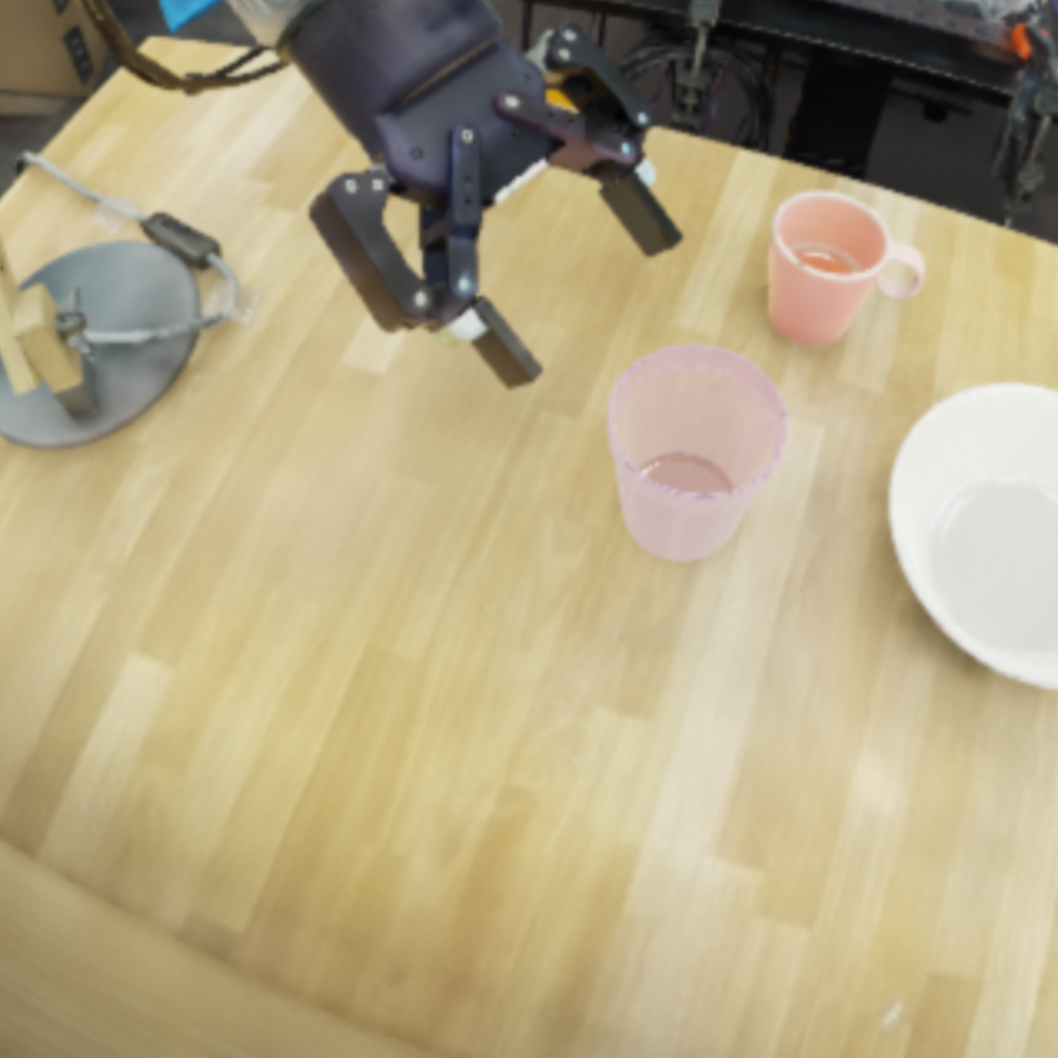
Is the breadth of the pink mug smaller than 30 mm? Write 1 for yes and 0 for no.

0

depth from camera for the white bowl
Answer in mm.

462 mm

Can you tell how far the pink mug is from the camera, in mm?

493 mm

